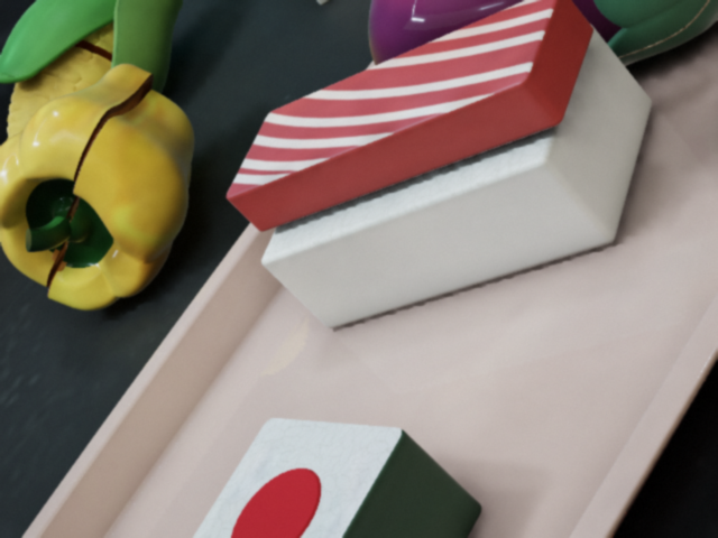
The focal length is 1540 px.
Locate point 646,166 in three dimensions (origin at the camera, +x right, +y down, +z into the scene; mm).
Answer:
(51, -18, 275)

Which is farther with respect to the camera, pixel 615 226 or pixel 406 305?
pixel 406 305

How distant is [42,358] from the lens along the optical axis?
409mm

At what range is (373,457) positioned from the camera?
0.232 meters

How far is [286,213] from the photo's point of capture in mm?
297

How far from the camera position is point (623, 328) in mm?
249

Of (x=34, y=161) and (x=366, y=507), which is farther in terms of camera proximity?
(x=34, y=161)

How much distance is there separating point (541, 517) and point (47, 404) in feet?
0.615

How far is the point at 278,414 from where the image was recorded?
30.2 centimetres

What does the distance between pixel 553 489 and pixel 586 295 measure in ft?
0.135

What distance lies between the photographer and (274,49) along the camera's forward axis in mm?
449

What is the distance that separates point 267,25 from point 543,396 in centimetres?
24.3

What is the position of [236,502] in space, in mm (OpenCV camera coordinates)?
(-20, 38, 250)

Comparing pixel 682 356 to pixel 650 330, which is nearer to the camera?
pixel 682 356

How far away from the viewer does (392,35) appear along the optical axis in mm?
308

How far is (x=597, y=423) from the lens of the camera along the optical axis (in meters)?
0.237

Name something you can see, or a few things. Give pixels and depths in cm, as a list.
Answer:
- striped toy slab [526,86]: 25.2 cm
- yellow toy bell pepper [93,267]: 38.9 cm
